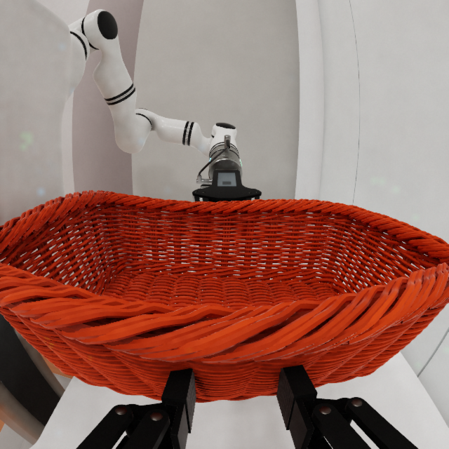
Q: How far in front of the tool tip does pixel (344, 372) sit along the gripper's axis, ignoring sideways offset? No need to be exact.
A: 2 cm.
Q: What's the along-axis gap between the gripper tips and pixel (396, 374)? No need to be exact.
A: 17 cm.
Q: Which way and how far, on each of its three axes, should the hand travel to reach pixel (27, 212)? No need to be exact.
A: 14 cm left, then 7 cm up, then 4 cm forward.
